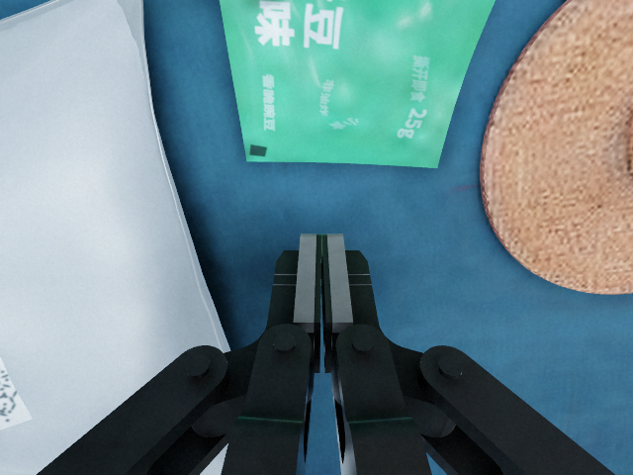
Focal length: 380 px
Q: What's the distance from my viewpoint to the spot at (x=628, y=203)?
[A] 183 mm
[B] 340 mm
[C] 1178 mm
[D] 633 mm
A: [A] 183 mm
Q: What's the distance from my viewpoint to the spot at (x=631, y=292)?
[A] 200 mm
[B] 372 mm
A: [A] 200 mm
Q: What's the distance from my viewpoint to the spot at (x=508, y=356)?
[A] 135 mm
[B] 83 mm
[C] 222 mm
A: [C] 222 mm
Q: What's the distance from my viewpoint to the spot at (x=189, y=24)?
[A] 394 mm
[B] 164 mm
[C] 254 mm
[D] 105 mm
A: [B] 164 mm
